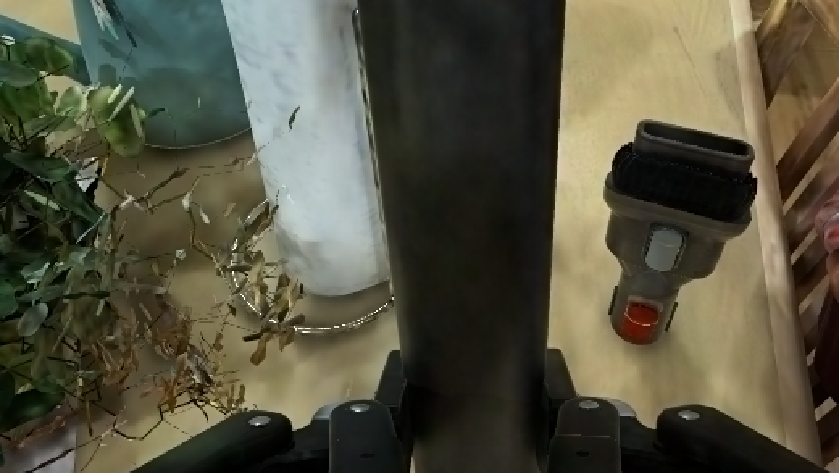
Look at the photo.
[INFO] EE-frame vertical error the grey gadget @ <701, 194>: Up: 3.1 cm
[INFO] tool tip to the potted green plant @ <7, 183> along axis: 25.0 cm
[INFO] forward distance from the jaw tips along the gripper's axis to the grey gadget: 16.6 cm
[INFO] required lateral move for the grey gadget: Right
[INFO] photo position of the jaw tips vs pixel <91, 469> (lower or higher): Higher
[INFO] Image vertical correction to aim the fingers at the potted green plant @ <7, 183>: Up
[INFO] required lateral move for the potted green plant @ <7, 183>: Left
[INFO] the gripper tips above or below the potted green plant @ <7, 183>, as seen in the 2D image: Below
